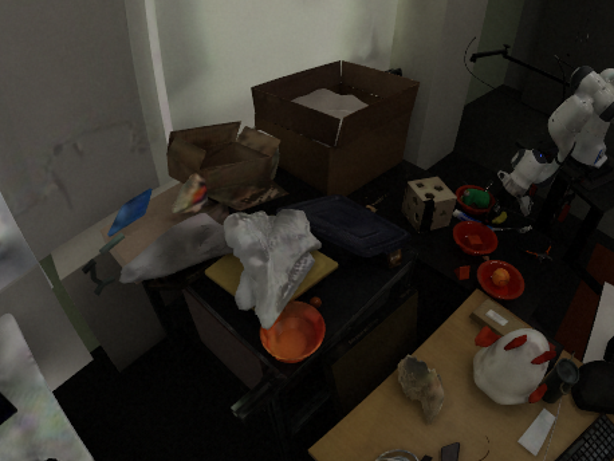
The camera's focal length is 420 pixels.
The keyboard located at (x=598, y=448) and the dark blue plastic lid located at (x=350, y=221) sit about 3 feet from each other.
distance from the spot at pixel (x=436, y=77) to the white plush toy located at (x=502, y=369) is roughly 7 feet
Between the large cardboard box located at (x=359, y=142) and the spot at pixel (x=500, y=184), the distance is 6 feet.
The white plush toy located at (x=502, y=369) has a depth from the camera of 3 feet.
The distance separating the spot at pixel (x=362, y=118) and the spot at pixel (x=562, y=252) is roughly 3 feet.
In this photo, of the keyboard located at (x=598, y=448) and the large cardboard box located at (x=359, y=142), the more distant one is the large cardboard box.
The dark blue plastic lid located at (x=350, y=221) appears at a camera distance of 4 feet.
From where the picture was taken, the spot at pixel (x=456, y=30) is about 8 feet away.
